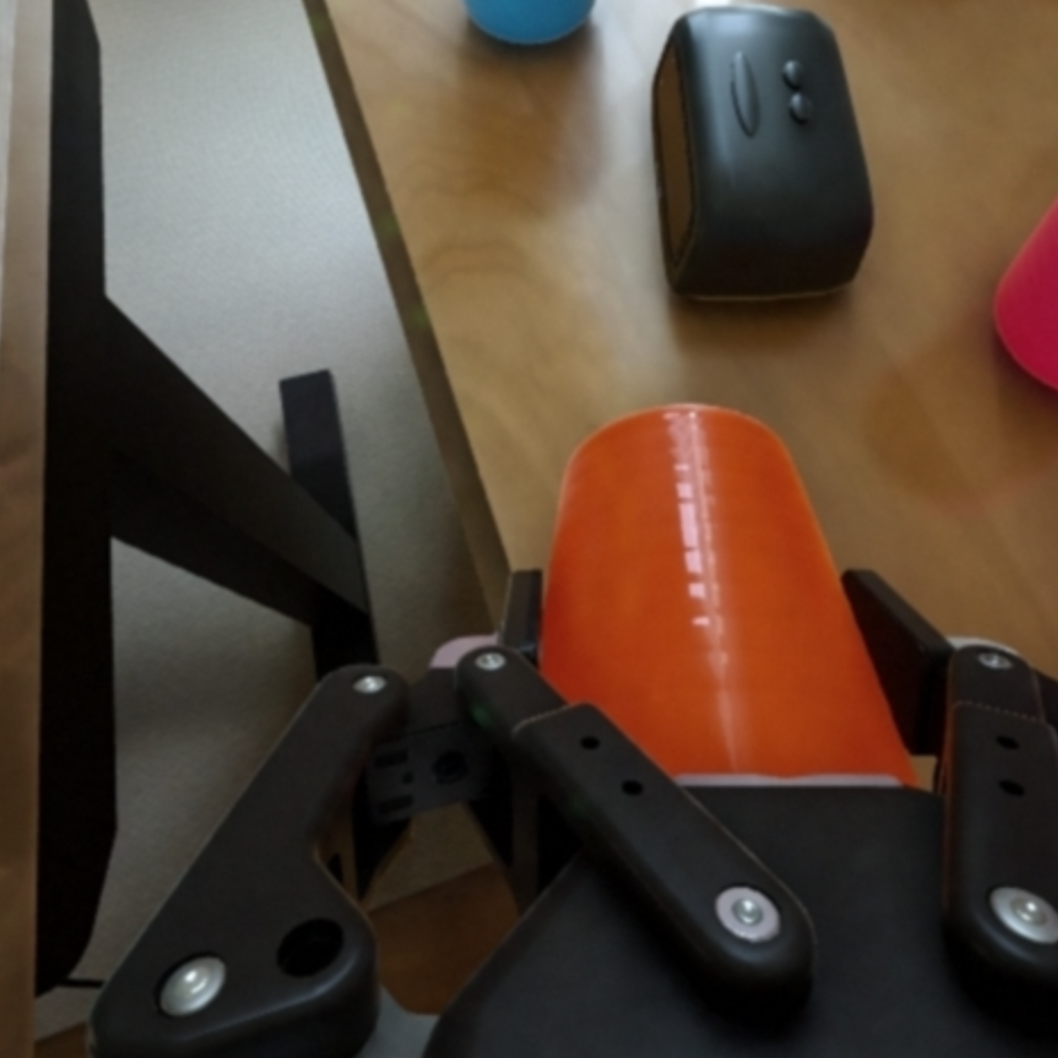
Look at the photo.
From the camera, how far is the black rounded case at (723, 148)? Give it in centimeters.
approx. 21.5 cm

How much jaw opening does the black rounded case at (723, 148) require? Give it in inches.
approx. 2.9 in

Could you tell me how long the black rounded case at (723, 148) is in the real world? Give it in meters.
approx. 0.104 m

